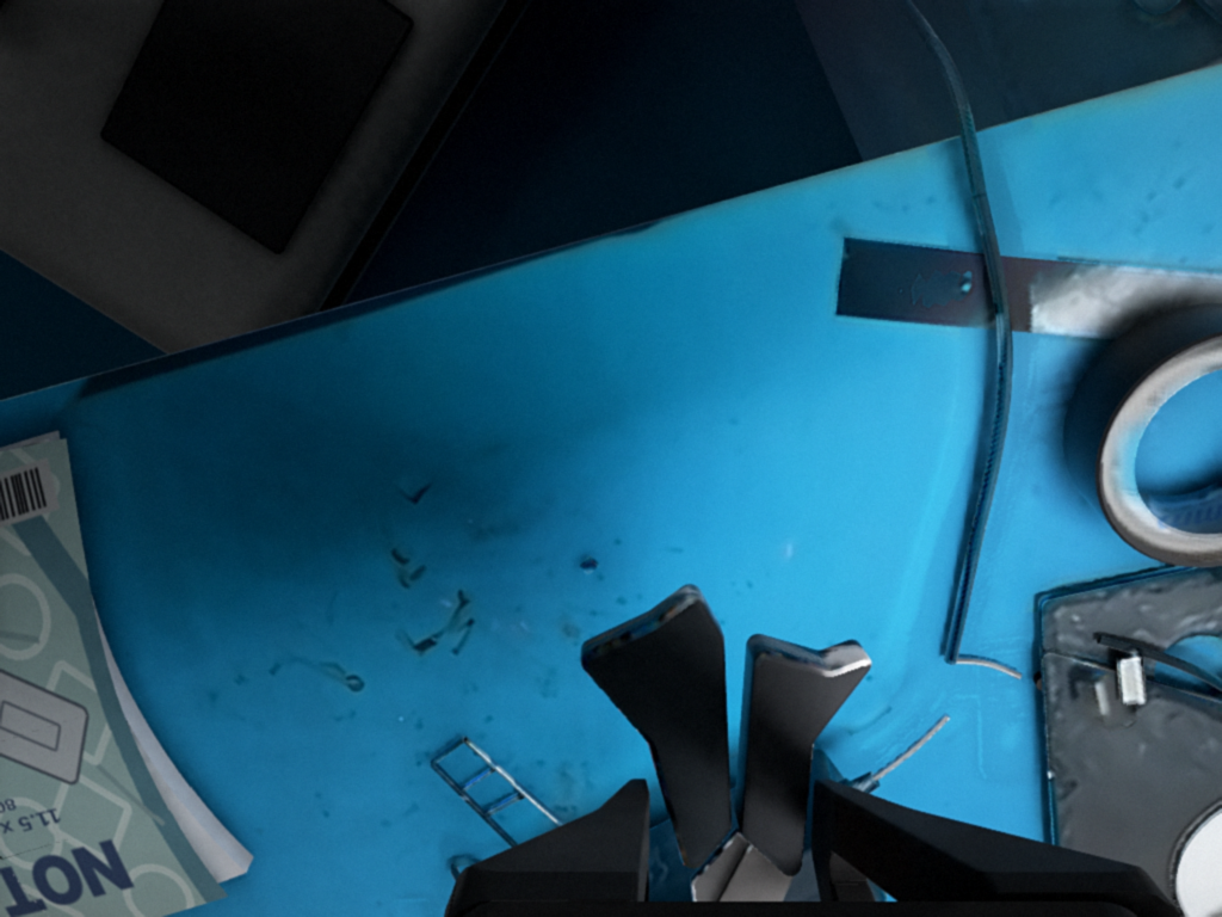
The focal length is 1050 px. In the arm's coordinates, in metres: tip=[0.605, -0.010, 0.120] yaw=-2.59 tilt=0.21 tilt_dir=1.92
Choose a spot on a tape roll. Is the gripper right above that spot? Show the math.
Tape roll: at (1167, 359)
Spot straight below the gripper: (710, 595)
Gap right in the image ≈ 0.087 m
Gap up in the image ≈ 0.066 m
Image right, in the arm's axes = (cos(yaw), sin(yaw)) = (cos(-2.59), sin(-2.59)) = (-0.852, -0.524)
Image up, in the arm's axes = (-sin(yaw), cos(yaw)) = (0.524, -0.852)
Move = gap right × image right + gap up × image up = 0.087 × (-0.852, -0.524) + 0.066 × (0.524, -0.852) = (-0.040, -0.102) m
New position = tip + move = (0.605, -0.010) + (-0.040, -0.102) = (0.565, -0.112) m
Distance to move = √((-0.040)² + (-0.102)²) = 0.110 m
Lined up (within 0.02 m)? 0.110 ≥ 0.02, so no
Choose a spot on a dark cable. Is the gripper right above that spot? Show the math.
Dark cable: at (1001, 305)
Spot straight below the gripper: (710, 595)
Gap right in the image ≈ 0.057 m
Gap up in the image ≈ 0.074 m
Image right, in the arm's axes = (cos(yaw), sin(yaw)) = (cos(-2.59), sin(-2.59)) = (-0.852, -0.524)
Image up, in the arm's axes = (-sin(yaw), cos(yaw)) = (0.524, -0.852)
Move = gap right × image right + gap up × image up = 0.057 × (-0.852, -0.524) + 0.074 × (0.524, -0.852) = (-0.010, -0.093) m
New position = tip + move = (0.605, -0.010) + (-0.010, -0.093) = (0.595, -0.103) m
Distance to move = √((-0.010)² + (-0.093)²) = 0.094 m
Lined up (within 0.02 m)? 0.094 ≥ 0.02, so no
